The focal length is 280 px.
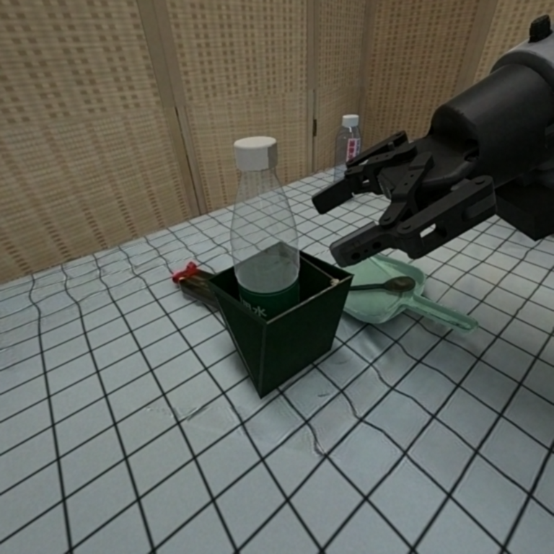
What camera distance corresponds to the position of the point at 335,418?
0.885ft

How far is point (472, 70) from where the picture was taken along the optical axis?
111.8 cm

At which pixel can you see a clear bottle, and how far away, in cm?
(257,222), 21.4 cm

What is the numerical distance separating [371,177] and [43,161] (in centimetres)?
71.1

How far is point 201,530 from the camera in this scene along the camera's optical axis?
21.1cm

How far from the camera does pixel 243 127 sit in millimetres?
839

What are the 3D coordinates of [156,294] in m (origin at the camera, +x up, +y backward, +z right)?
(-0.027, -0.431, -0.185)

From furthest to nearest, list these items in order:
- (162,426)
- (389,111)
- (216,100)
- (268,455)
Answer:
(389,111)
(216,100)
(162,426)
(268,455)

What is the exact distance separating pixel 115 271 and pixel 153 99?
0.443 m

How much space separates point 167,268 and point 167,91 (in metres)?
0.466

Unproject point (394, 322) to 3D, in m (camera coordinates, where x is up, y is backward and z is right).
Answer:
(-0.058, -0.361, 0.152)

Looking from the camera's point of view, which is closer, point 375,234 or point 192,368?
point 375,234

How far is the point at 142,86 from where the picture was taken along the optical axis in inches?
25.03

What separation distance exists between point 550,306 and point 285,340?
368 millimetres

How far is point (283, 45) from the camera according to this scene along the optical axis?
2.676 ft

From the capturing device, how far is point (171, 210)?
809 mm

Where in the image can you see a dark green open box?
(311, 321)

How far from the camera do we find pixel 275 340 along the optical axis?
24.7 cm

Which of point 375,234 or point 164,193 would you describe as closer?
point 375,234

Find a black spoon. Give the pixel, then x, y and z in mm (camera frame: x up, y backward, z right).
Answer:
(403, 280), at (-6, -410, 185)
